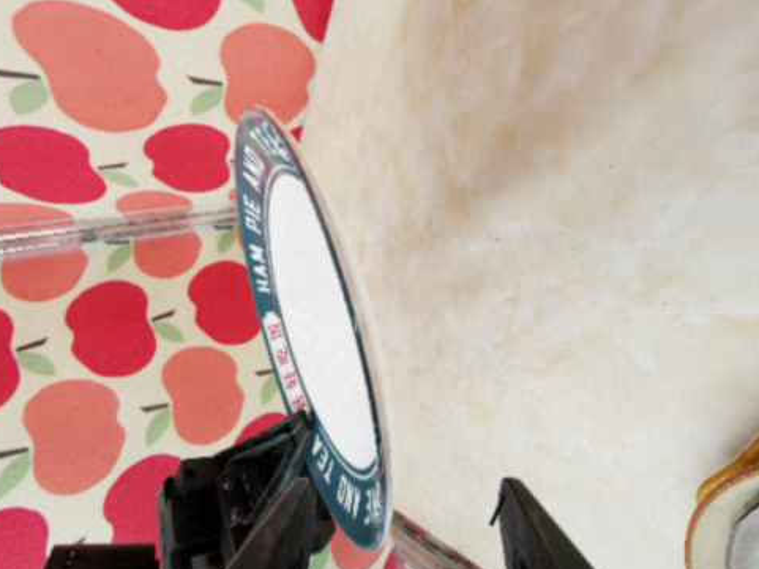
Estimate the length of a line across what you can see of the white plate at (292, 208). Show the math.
True span ≈ 13.8 cm
Edges: (258, 105), (379, 548)
Span in pixels = √((379 - 258)² + (548 - 105)²) = 459 px
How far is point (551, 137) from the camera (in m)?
0.229
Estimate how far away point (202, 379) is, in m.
0.704
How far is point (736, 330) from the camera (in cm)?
17.0
